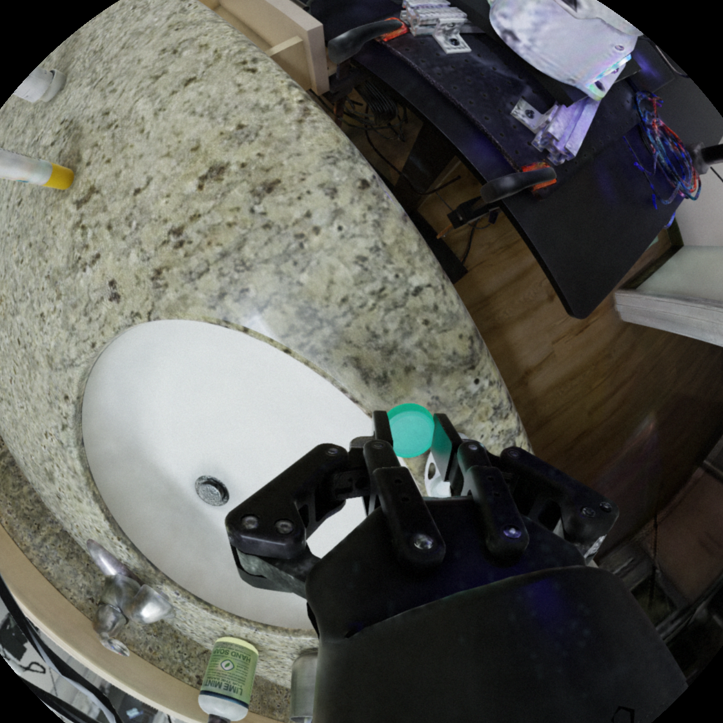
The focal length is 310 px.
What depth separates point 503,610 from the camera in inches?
1.18

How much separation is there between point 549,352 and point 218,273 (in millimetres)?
1240

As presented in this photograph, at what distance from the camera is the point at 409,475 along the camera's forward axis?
3.75 inches

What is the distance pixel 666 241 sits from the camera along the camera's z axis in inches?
38.58

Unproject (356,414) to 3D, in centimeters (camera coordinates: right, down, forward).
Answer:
(-0.5, 5.1, 29.7)

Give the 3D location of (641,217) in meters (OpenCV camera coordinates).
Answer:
(0.407, -0.220, 0.288)

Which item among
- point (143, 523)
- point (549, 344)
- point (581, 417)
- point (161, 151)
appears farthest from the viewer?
point (581, 417)

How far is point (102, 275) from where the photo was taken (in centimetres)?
18.1

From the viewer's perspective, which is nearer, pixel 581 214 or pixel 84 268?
pixel 84 268

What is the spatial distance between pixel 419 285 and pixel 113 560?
1.524ft

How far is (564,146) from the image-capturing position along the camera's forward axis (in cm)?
22.4

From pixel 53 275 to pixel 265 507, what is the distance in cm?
29.8

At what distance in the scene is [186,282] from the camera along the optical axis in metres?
0.188

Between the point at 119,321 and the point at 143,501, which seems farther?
the point at 143,501

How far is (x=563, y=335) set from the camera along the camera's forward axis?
3.538 ft

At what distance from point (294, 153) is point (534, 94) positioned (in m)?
0.333

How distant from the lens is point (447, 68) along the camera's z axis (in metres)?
0.237
